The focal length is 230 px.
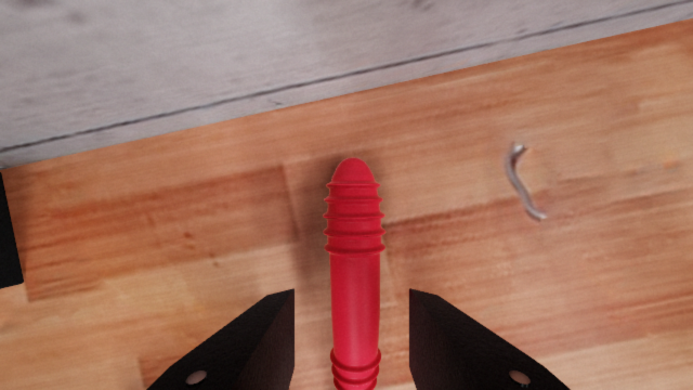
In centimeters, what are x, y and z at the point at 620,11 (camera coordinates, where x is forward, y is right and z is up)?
(7.4, 8.9, 6.0)

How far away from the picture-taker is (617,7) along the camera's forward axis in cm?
7.1

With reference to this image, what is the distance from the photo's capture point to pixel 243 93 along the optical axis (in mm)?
75

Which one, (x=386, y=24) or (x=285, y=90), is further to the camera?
(x=285, y=90)

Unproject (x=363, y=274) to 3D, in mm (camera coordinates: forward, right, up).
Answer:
(71, 5, -25)

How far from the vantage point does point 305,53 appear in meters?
0.061

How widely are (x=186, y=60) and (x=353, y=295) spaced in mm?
77

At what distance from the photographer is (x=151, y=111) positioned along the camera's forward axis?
0.073 meters

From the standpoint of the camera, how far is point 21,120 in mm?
64

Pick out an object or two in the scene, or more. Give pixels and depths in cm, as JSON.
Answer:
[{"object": "spoon", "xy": [350, 284], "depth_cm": 7.1}]

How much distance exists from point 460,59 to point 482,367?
0.302 feet

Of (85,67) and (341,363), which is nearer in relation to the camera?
(85,67)

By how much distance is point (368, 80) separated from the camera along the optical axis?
0.275 ft

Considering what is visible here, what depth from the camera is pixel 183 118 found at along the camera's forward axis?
0.271 ft

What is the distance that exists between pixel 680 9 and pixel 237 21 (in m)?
0.148

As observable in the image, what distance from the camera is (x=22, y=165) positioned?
0.093 m
